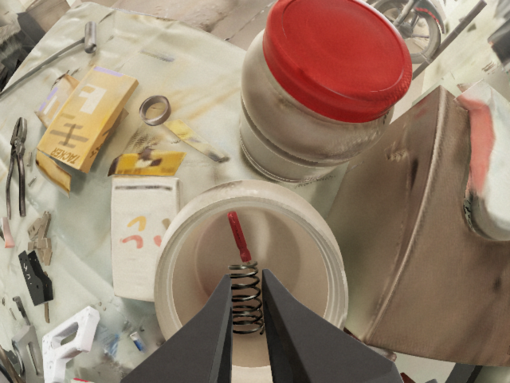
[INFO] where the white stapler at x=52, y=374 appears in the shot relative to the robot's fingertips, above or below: below
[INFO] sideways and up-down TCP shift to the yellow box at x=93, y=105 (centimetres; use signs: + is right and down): (-22.5, -8.7)
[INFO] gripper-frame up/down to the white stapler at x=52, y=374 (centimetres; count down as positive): 25.5
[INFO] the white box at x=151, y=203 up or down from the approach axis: down
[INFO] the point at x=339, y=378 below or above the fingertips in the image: below
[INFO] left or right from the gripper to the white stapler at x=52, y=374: left
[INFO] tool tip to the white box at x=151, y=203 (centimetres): 23.0
